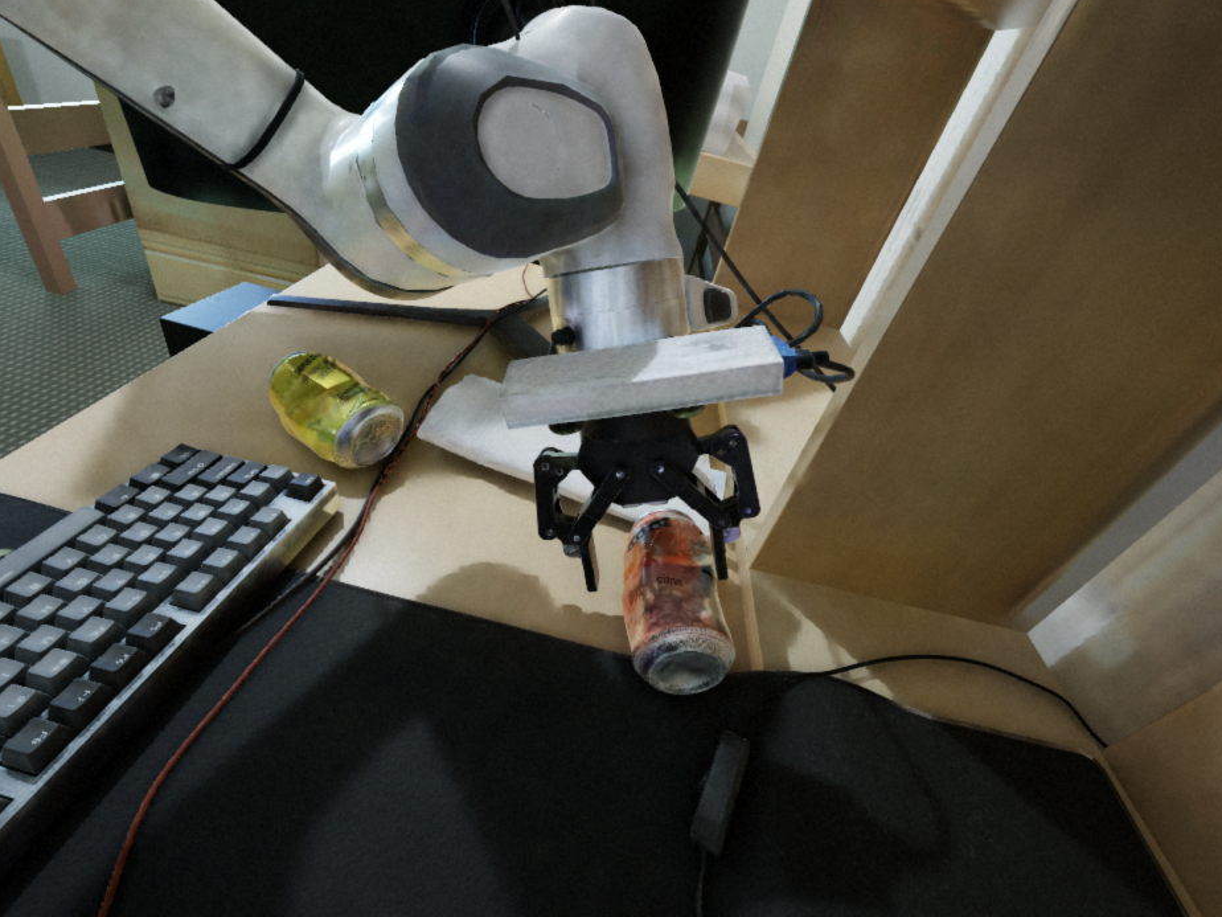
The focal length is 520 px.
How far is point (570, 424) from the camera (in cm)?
26.1
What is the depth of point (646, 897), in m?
0.26
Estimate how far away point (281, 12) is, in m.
0.46
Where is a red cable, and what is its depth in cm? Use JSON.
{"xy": [244, 676], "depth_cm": 30.0}
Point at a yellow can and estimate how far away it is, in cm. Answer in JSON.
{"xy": [347, 438], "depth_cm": 42.2}
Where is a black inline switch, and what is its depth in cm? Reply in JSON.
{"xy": [720, 809], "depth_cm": 27.7}
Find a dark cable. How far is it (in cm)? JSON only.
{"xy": [274, 604], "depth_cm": 33.7}
